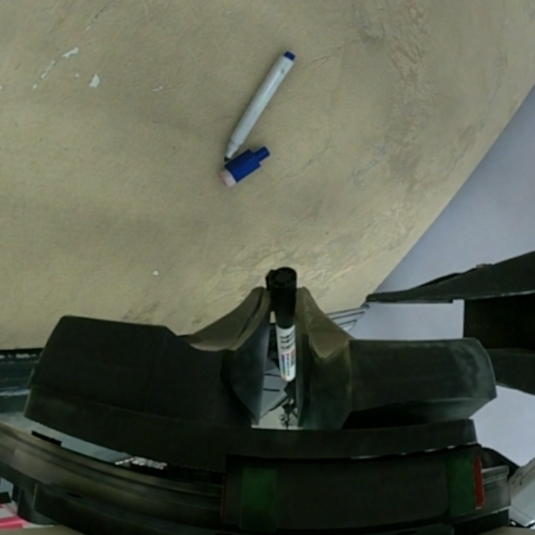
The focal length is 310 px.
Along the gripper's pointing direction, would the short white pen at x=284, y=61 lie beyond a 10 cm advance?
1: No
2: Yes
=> 2
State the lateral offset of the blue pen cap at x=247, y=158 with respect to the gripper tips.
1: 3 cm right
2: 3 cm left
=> 2
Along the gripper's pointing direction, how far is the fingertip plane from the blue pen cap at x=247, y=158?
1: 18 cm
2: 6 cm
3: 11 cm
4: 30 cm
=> 3
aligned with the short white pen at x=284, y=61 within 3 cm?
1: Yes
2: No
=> 2
